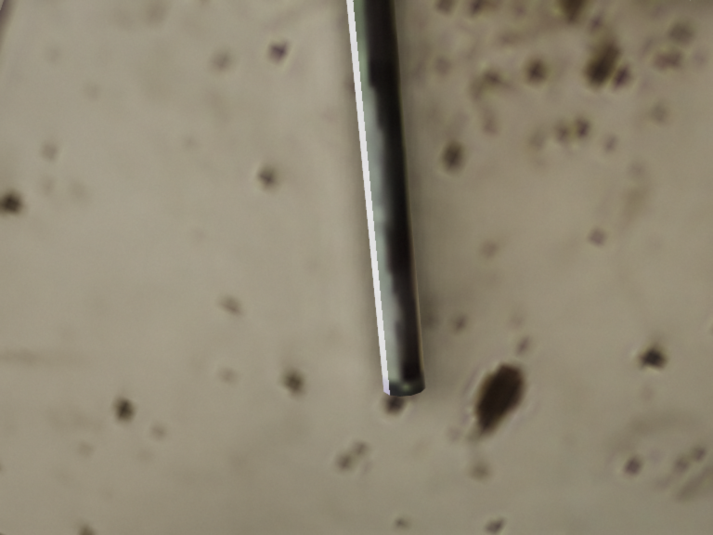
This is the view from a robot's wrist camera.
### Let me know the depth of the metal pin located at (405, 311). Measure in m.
roughly 0.159m

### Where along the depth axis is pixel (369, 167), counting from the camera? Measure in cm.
roughly 15.3cm

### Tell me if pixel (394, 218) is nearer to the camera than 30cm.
yes

